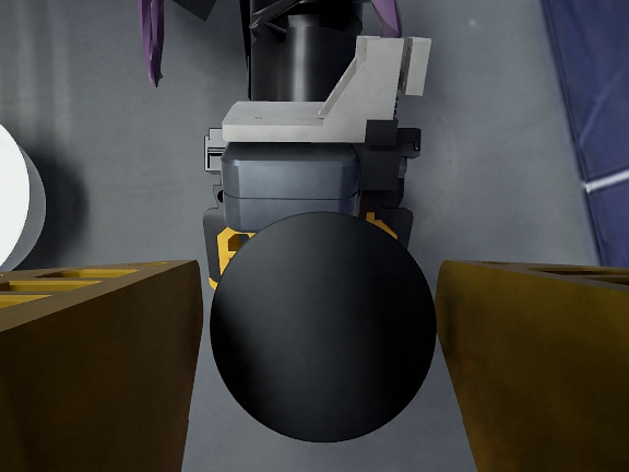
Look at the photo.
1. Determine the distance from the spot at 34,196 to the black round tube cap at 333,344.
approx. 8.7 inches
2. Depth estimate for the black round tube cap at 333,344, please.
approx. 2.9 inches
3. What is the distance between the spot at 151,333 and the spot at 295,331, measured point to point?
approx. 1.2 inches
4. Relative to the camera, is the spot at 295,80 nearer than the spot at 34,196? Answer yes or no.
yes
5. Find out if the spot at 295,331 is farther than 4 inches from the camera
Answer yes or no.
no
